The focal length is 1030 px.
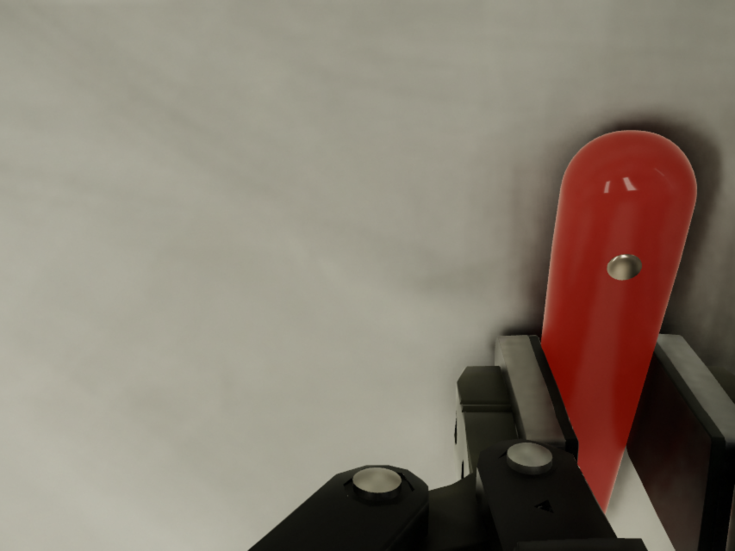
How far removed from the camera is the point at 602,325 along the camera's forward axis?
14.5 cm

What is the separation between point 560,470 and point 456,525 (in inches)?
0.54

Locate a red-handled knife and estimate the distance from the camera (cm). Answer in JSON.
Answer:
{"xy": [622, 235], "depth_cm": 13.5}

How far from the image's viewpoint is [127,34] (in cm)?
13.0

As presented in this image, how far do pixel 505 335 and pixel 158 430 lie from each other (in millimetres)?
62

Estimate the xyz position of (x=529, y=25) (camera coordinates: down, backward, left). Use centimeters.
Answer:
(-3.2, -13.0, -2.0)

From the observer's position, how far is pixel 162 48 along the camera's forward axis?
132 millimetres

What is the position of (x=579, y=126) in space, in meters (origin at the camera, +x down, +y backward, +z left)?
(-0.020, -0.140, -0.029)

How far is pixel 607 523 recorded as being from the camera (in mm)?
109

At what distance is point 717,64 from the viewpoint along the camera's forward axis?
0.440 ft

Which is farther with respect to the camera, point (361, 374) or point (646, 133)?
point (361, 374)

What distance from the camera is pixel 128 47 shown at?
0.132 meters

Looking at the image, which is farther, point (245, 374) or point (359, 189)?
point (245, 374)

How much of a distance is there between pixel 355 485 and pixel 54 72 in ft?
0.217

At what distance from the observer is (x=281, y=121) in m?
0.139

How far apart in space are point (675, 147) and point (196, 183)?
65mm

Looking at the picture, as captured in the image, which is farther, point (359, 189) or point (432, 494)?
point (359, 189)

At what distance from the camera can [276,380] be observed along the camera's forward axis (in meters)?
0.170
